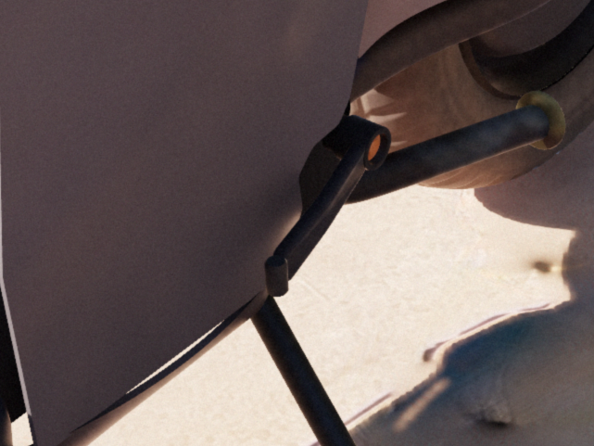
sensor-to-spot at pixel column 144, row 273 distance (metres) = 1.57
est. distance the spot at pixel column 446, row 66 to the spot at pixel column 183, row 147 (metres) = 0.41
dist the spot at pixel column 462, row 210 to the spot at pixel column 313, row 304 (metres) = 0.14
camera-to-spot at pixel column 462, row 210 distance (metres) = 2.06
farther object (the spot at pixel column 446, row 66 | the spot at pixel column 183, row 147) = spot at pixel column 446, row 66
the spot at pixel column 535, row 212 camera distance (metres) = 2.05
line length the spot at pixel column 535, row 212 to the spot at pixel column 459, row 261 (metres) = 0.07
